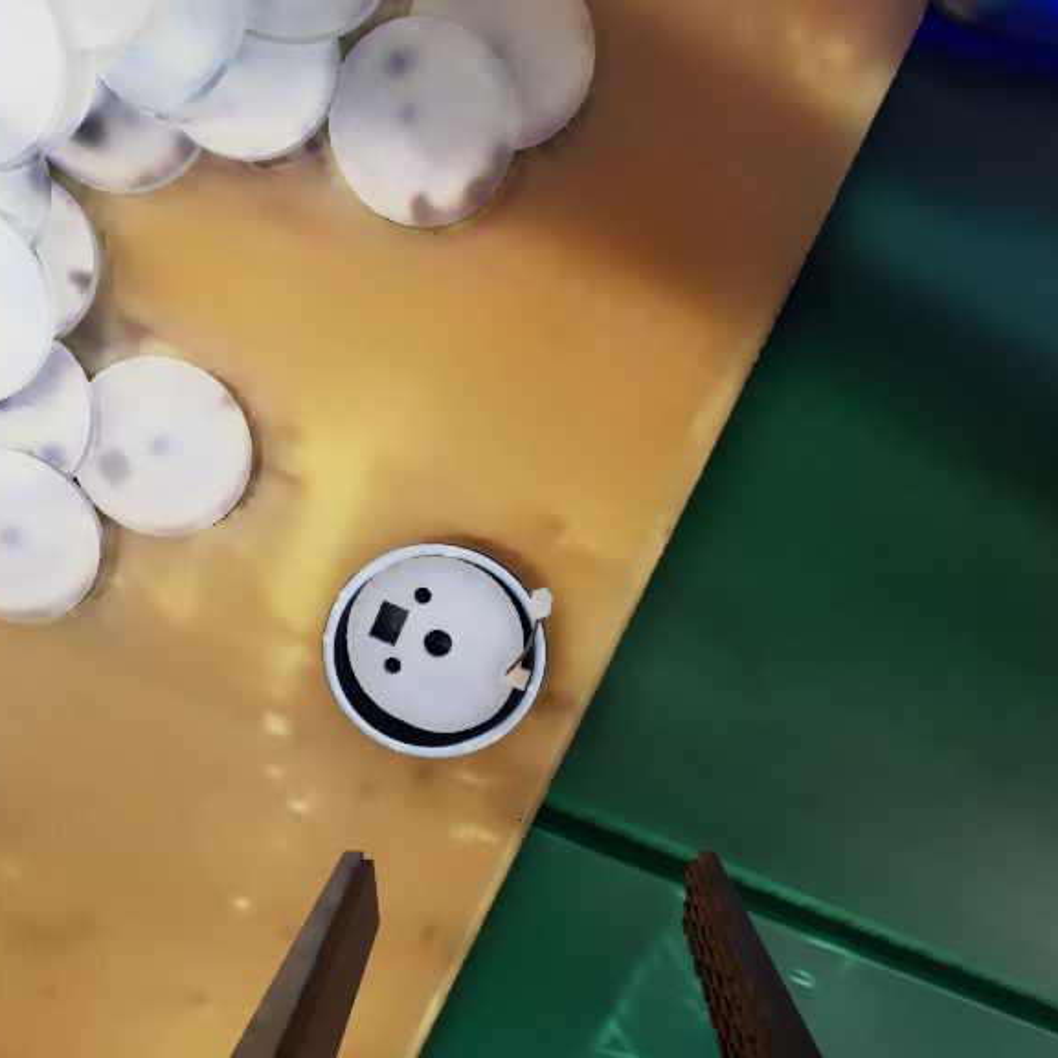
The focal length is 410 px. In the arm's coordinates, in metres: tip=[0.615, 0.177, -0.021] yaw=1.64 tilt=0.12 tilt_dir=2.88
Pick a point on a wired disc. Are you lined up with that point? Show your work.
Wired disc: at (489, 632)
Going straight down, the gripper lands at: (528, 768)
Error right in the picture ≈ -0.011 m
Error up in the picture ≈ 0.052 m
Picture right, in the arm's axes = (cos(yaw), sin(yaw)) = (cos(1.64), sin(1.64)) = (-0.069, 0.998)
Picture up, in the arm's axes = (-sin(yaw), cos(yaw)) = (-0.998, -0.069)
Move = error right · picture right + error up · picture up = -0.011 · (-0.069, 0.998) + 0.052 · (-0.998, -0.069) = (-0.051, -0.015) m
Goal = tip + move = (0.615, 0.177) + (-0.051, -0.015) = (0.564, 0.162) m
Length of the move = √((-0.051)² + (-0.015)²) = 0.053 m
Lined up (within 0.02 m)? 0.053 ≥ 0.02, so no
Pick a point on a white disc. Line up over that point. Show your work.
White disc: at (392, 98)
Going straight down, the gripper lands at: (528, 768)
Error right in the picture ≈ -0.038 m
Error up in the picture ≈ 0.205 m
Picture right, in the arm's axes = (cos(yaw), sin(yaw)) = (cos(1.64), sin(1.64)) = (-0.069, 0.998)
Picture up, in the arm's axes = (-sin(yaw), cos(yaw)) = (-0.998, -0.069)
Move = error right · picture right + error up · picture up = -0.038 · (-0.069, 0.998) + 0.205 · (-0.998, -0.069) = (-0.202, -0.052) m
Goal = tip + move = (0.615, 0.177) + (-0.202, -0.052) = (0.413, 0.125) m
Length of the move = √((-0.202)² + (-0.052)²) = 0.209 m
Already lined up (within 0.02 m)? 0.209 ≥ 0.02, so no
